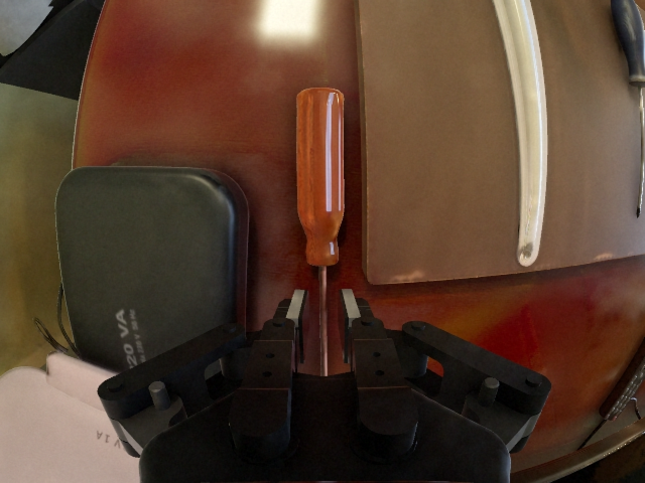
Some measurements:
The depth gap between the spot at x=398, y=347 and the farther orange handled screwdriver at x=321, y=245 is 4.6 cm.
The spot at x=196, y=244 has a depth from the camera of 13.3 cm.
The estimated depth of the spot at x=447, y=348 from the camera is 8.8 cm.
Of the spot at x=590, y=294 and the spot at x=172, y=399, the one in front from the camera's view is the spot at x=172, y=399.
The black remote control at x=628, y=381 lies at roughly 18.0 cm from the camera.
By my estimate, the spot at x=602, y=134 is 13.1 cm from the camera.
